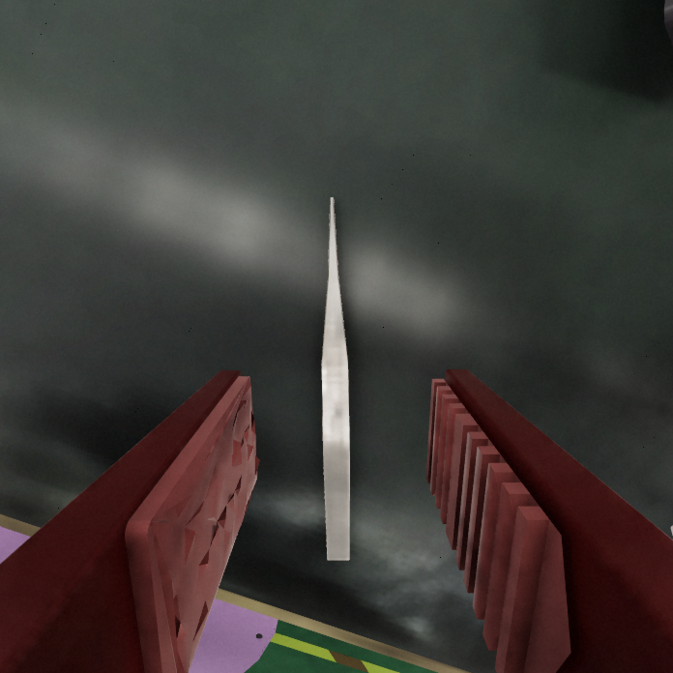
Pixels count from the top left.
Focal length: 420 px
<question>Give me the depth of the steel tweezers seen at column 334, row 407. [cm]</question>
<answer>About 13.6 cm from the camera.</answer>
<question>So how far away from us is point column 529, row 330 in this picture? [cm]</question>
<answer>Roughly 13.4 cm.</answer>
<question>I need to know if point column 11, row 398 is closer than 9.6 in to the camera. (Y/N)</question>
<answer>Y.</answer>
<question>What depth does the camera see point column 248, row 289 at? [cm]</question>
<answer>It's roughly 13.2 cm from the lens.</answer>
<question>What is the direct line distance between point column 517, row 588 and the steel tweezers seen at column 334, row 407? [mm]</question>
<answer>~100 mm</answer>
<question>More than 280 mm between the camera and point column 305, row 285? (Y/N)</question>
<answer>N.</answer>
